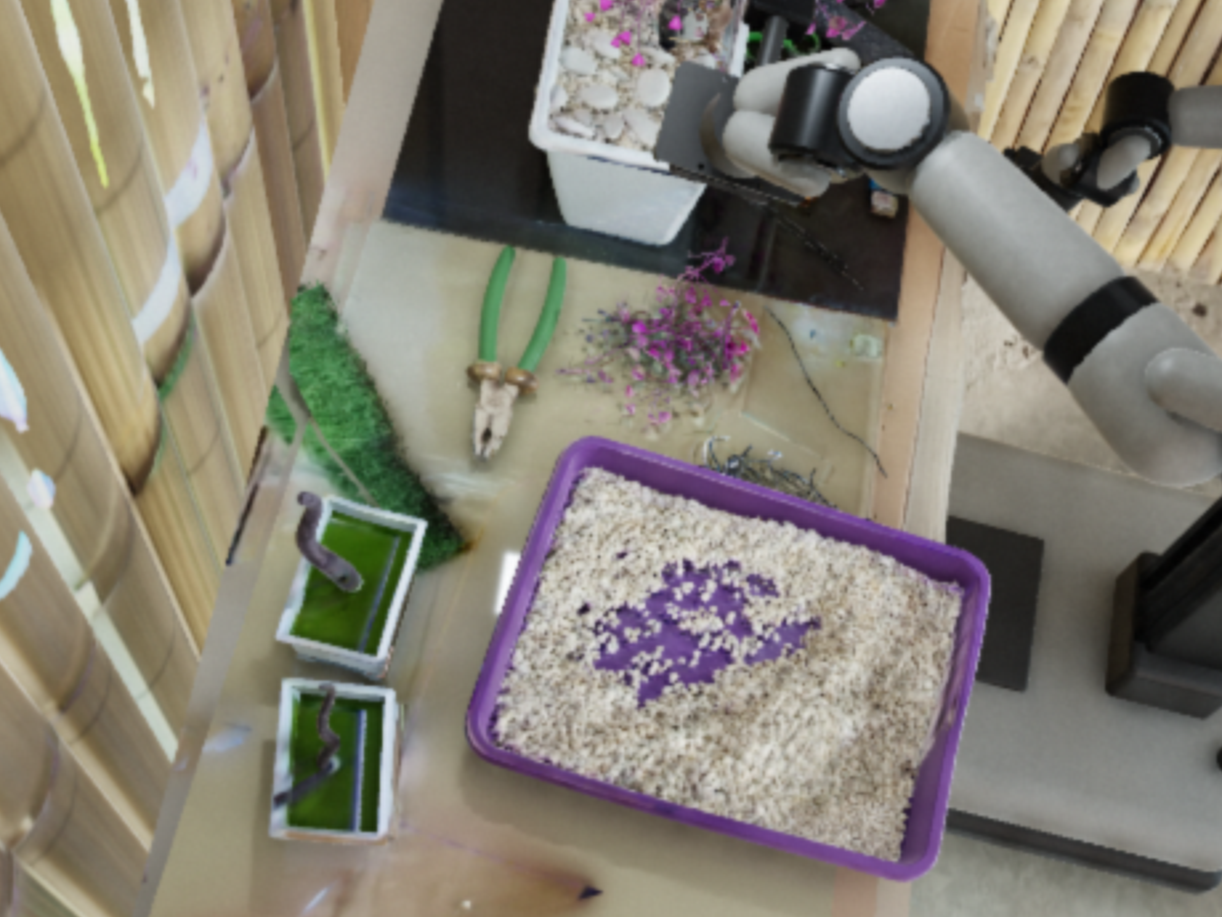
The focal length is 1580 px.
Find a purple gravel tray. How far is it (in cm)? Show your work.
Position in the image: (726, 612)
Endpoints: (507, 588), (961, 730)
Size in the image = √((961 - 507)² + (730 - 588)²) = 476 px
Actual size ≈ 32.1 cm
Distance = focal length × actual size / size in the image = 1580 × 32.1 / 476 = 106.6 cm
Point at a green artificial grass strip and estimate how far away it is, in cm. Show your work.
Position in the image: (336, 389)
Endpoints: (329, 445), (387, 413)
Size in the image = √((387 - 329)² + (445 - 413)²) = 66 px
Actual size ≈ 4.8 cm
Distance = focal length × actual size / size in the image = 1580 × 4.8 / 66 = 114.9 cm
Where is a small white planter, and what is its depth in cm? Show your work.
Position in the image: (373, 562)
Endpoints: (322, 661), (366, 505)
Size in the image = √((366 - 322)² + (661 - 505)²) = 162 px
Actual size ≈ 10.8 cm
Distance = focal length × actual size / size in the image = 1580 × 10.8 / 162 = 105.3 cm
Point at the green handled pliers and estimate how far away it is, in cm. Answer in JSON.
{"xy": [482, 373], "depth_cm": 115.9}
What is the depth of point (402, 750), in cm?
105.3
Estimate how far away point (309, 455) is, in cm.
113.4
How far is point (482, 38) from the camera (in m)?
1.31
